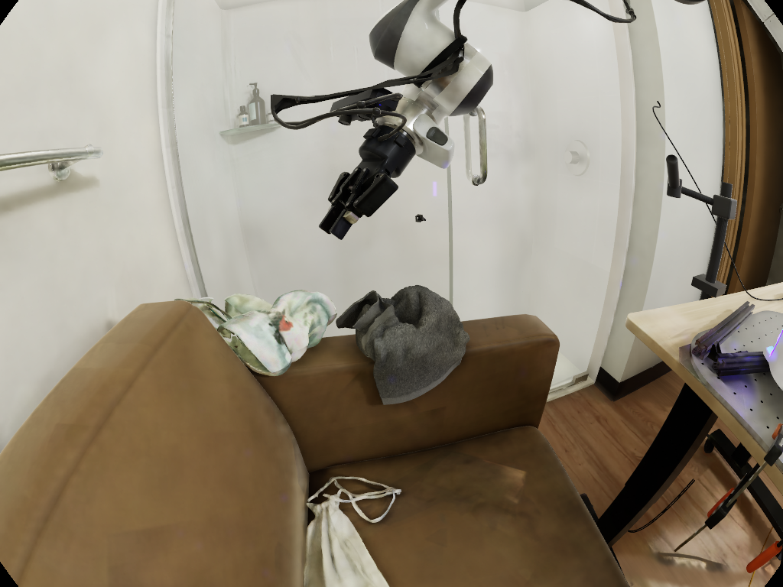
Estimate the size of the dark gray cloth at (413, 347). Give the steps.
True size: about 17.3 cm
Edge pixels: (384, 298), (436, 385)
Size in the image = sqrt((436 - 384)^2 + (385 - 298)^2) = 101 px
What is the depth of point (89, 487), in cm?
15.0
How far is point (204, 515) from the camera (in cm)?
23.7
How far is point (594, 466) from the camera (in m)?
0.937
